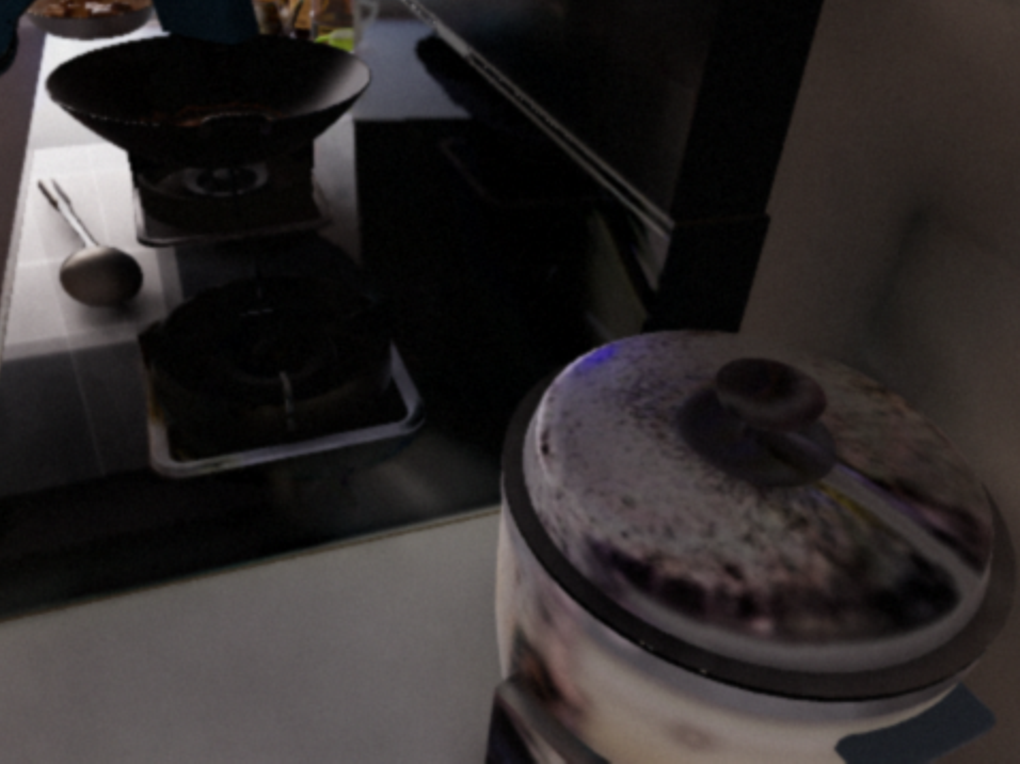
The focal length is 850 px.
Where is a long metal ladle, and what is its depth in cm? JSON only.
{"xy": [88, 282], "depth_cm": 94.2}
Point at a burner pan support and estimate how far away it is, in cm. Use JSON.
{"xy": [216, 306], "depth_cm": 91.3}
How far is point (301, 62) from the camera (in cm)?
123.3
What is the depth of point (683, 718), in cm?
38.3
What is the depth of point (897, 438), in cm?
44.0
